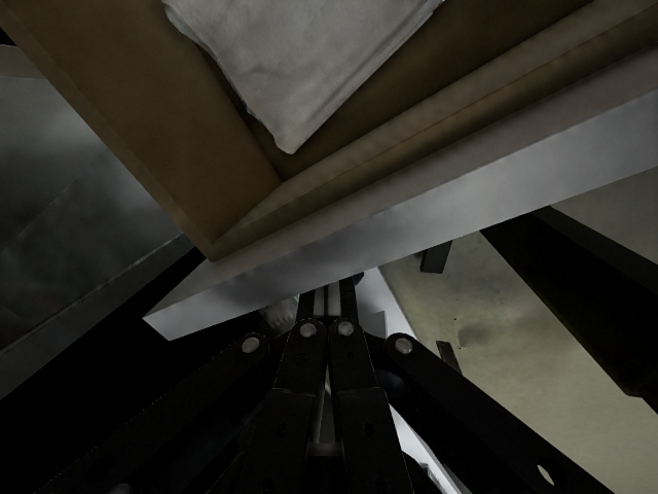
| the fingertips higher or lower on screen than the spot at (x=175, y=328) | higher |
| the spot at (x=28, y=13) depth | 95 millimetres |
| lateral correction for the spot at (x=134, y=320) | left |
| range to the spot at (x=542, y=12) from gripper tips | 222 millimetres |
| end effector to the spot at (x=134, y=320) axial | 9 millimetres |
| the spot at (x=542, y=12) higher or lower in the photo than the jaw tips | higher |
